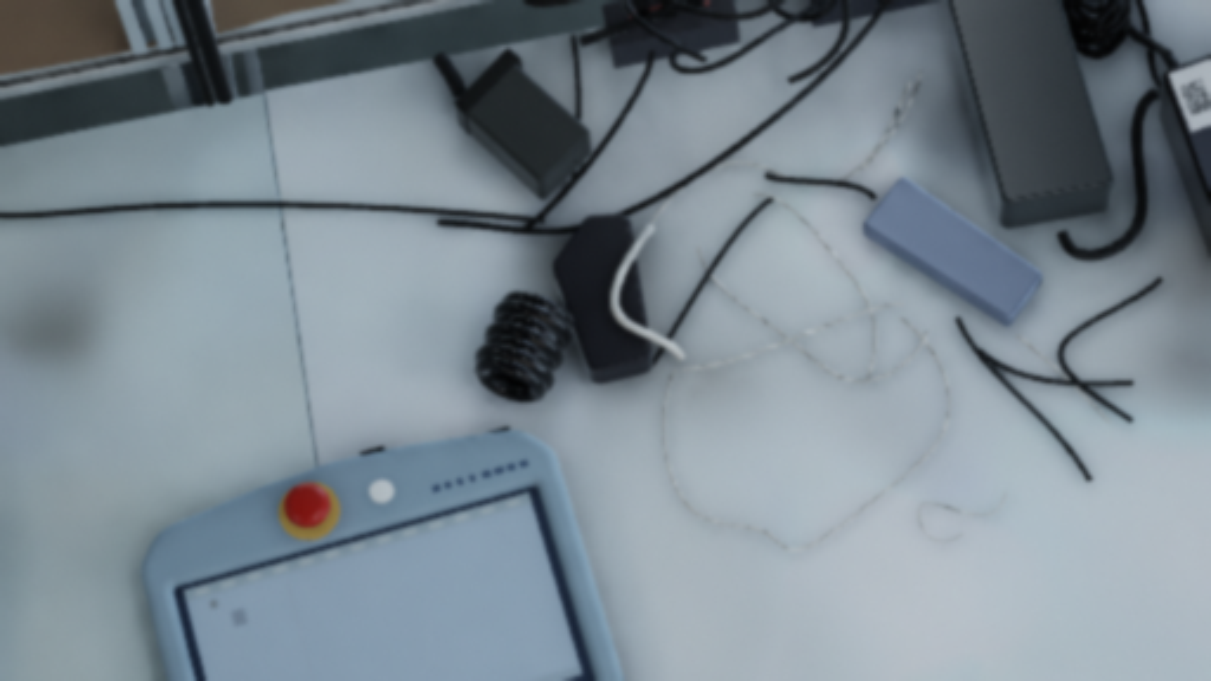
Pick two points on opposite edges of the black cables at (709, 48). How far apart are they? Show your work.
True size ≈ 4.5 cm
Edge pixels: (709, 9), (709, 70)
Apparent size = 70 - 9 = 61 px
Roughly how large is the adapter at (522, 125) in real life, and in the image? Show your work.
True size ≈ 9.8 cm
Edge pixels: (477, 80), (572, 174)
Apparent size = sqrt((572 - 477)^2 + (174 - 80)^2) = 134 px
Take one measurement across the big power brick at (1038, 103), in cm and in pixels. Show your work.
True size ≈ 8.6 cm
Edge pixels: (972, 121), (1087, 90)
Apparent size = sqrt((1087 - 972)^2 + (121 - 90)^2) = 119 px
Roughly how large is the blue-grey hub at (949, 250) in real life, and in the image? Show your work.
True size ≈ 13.1 cm
Edge pixels: (879, 203), (1028, 302)
Apparent size = sqrt((1028 - 879)^2 + (302 - 203)^2) = 179 px
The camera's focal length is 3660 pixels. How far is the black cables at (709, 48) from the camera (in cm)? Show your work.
Distance = focal length * true size / apparent size = 3660 * 4.5 / 61 = 270.0 cm
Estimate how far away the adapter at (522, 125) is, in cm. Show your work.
Distance = focal length * true size / apparent size = 3660 * 9.8 / 134 = 267.7 cm
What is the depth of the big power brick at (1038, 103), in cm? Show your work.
Distance = focal length * true size / apparent size = 3660 * 8.6 / 119 = 264.5 cm
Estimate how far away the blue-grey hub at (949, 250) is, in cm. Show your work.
Distance = focal length * true size / apparent size = 3660 * 13.1 / 179 = 267.9 cm
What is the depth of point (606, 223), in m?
2.64
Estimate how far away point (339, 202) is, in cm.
268.7
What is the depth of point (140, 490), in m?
2.60
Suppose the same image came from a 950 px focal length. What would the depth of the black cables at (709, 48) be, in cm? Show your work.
Distance = focal length * true size / apparent size = 950 * 4.5 / 61 = 70.1 cm
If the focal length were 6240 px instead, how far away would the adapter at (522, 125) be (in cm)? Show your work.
Distance = focal length * true size / apparent size = 6240 * 9.8 / 134 = 456.4 cm
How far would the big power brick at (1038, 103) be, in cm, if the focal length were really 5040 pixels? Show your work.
Distance = focal length * true size / apparent size = 5040 * 8.6 / 119 = 364.2 cm
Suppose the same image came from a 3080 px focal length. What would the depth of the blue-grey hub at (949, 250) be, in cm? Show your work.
Distance = focal length * true size / apparent size = 3080 * 13.1 / 179 = 225.4 cm
